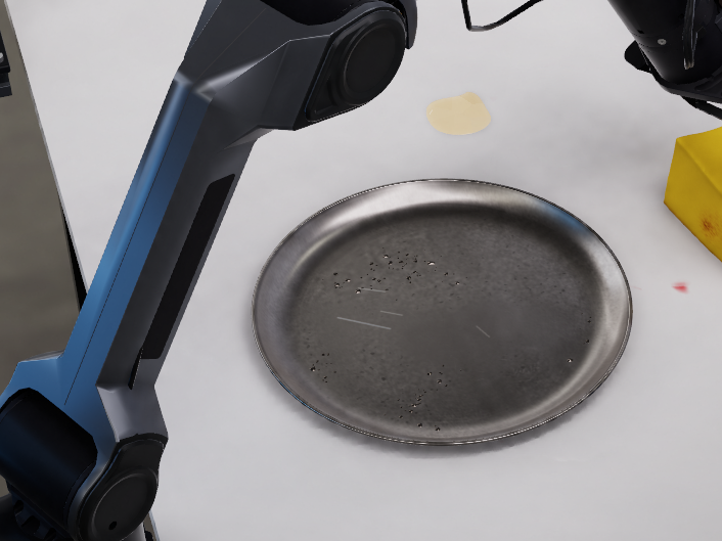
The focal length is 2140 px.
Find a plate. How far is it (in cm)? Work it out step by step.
Location: (372, 288)
Opposite edges: (251, 311), (633, 311)
Size in pixels = 633 - 251 = 382 px
Real size ≈ 26.6 cm
Distance = focal length * real size / size in pixels = 2140 * 26.6 / 382 = 149.0 cm
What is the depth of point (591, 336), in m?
1.481
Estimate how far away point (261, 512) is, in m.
1.380
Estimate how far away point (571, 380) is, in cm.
145.1
